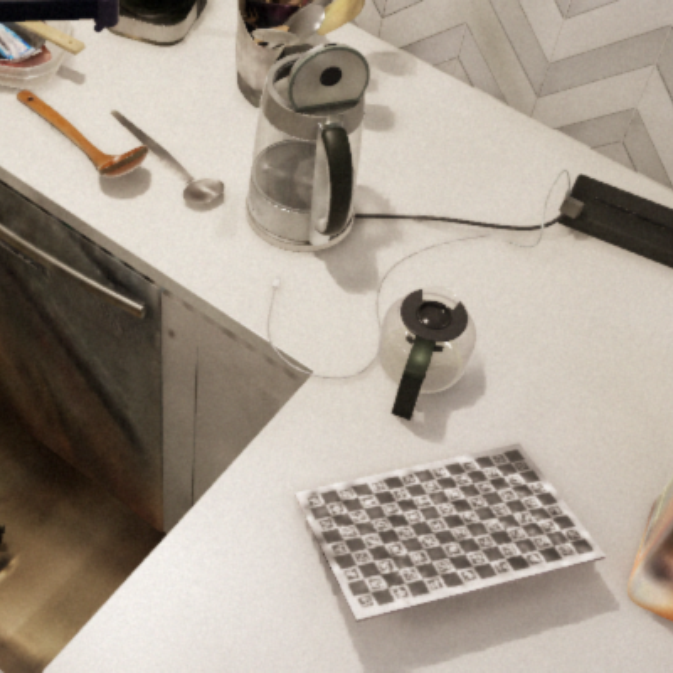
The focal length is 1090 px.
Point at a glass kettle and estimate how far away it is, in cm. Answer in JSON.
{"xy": [320, 174], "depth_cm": 141.3}
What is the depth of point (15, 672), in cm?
205.2
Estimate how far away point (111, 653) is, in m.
1.16
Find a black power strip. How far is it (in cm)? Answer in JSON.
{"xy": [657, 243], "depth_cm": 156.0}
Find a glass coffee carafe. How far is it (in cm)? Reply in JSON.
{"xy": [426, 318], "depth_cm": 135.1}
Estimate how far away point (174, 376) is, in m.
1.69
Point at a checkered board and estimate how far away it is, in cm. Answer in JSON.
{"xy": [507, 525], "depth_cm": 124.2}
